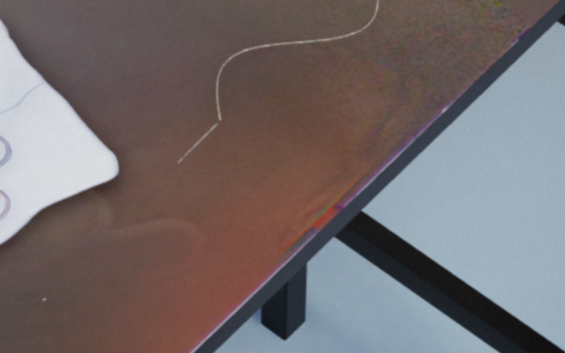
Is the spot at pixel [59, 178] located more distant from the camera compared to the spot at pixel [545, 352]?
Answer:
no
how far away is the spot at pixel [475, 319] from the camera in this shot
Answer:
2.17 m
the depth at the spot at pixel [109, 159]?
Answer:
1.41 m
